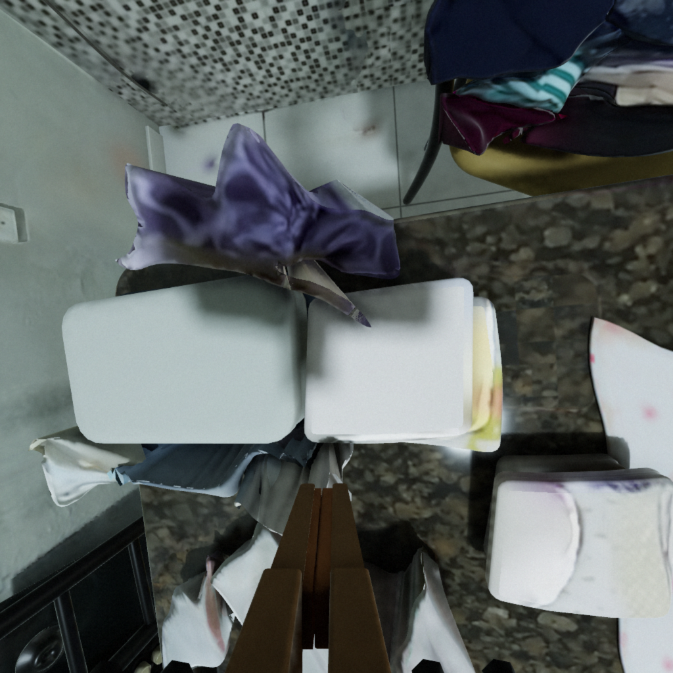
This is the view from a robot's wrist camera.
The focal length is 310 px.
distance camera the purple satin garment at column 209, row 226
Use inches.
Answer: ~6.2 inches
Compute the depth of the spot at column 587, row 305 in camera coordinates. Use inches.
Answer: ~9.3 inches
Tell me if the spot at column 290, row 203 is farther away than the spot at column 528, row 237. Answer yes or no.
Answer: No
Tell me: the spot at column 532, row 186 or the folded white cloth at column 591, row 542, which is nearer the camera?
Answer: The folded white cloth at column 591, row 542
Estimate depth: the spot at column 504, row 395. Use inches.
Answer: ~10.0 inches
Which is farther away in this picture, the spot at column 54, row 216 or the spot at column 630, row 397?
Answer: The spot at column 54, row 216
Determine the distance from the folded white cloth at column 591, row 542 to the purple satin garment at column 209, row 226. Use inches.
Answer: ~12.1 inches
